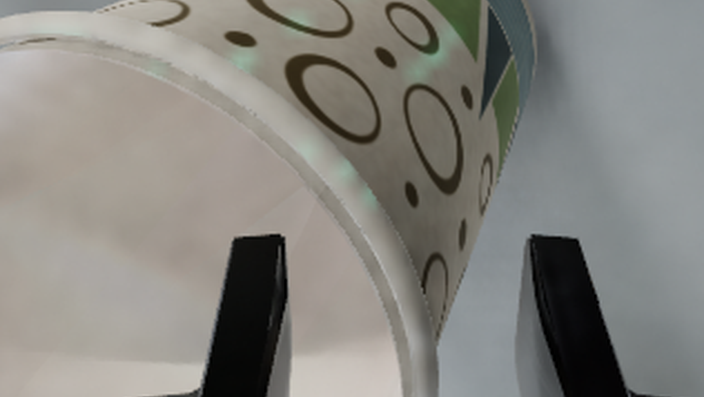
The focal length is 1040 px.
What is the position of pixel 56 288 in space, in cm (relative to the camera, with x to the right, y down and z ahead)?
(-5.2, 1.6, 18.6)

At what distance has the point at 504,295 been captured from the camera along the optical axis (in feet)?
0.849

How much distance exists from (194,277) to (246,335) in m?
0.094

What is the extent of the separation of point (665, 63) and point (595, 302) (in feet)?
0.363

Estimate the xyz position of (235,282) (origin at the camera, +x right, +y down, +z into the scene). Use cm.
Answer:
(-1.4, 1.0, 12.1)

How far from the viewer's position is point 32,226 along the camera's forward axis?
182 millimetres

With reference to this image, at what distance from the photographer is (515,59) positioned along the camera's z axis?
19.9 cm

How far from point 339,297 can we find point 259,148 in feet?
0.142

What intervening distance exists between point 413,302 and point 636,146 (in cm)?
11.8

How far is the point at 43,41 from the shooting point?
129mm

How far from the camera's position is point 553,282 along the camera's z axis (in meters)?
0.122

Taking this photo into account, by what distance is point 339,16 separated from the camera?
0.151 m

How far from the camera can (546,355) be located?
0.367ft

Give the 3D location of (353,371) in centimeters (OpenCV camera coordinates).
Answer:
(0.0, 3.1, 18.6)

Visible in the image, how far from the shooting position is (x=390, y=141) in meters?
0.138

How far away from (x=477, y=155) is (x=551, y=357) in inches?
2.41

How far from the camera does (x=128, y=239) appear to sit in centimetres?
20.0

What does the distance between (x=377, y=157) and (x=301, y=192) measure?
0.326ft

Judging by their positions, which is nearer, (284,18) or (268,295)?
(268,295)
